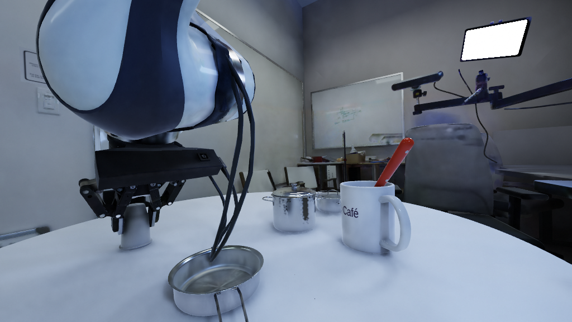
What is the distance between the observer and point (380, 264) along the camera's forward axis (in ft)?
0.863

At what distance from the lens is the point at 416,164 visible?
127.9 cm

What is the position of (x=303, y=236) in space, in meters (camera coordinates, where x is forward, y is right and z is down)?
(0.367, 0.032, 0.138)

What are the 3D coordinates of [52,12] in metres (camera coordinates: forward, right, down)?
(0.117, -0.137, -0.087)

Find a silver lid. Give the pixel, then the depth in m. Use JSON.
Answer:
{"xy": [297, 192], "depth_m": 0.392}

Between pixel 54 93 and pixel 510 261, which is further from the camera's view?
pixel 510 261

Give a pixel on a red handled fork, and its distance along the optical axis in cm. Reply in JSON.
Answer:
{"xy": [391, 166], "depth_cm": 26.9}

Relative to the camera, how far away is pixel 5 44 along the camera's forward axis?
83.7 centimetres

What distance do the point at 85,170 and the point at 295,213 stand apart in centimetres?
124.2

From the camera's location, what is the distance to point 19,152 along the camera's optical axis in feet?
2.823

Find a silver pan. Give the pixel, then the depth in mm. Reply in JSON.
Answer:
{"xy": [236, 263], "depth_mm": 267}

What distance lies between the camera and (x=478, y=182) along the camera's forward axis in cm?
115.0

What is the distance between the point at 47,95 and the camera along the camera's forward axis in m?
0.925

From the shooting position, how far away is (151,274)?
0.257 meters

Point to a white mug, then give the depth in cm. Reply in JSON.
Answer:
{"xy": [368, 228], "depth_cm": 29.1}

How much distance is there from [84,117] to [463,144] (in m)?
1.620

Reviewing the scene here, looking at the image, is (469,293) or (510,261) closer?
(469,293)

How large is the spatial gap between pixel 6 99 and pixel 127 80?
1.305 metres

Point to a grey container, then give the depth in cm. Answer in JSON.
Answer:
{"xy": [138, 214], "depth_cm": 33.9}

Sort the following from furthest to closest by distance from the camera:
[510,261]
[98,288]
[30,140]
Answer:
[30,140] > [510,261] > [98,288]

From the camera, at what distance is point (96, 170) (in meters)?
0.198

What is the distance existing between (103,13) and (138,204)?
0.320 metres

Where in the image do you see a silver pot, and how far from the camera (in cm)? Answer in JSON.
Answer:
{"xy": [294, 211], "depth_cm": 37.9}
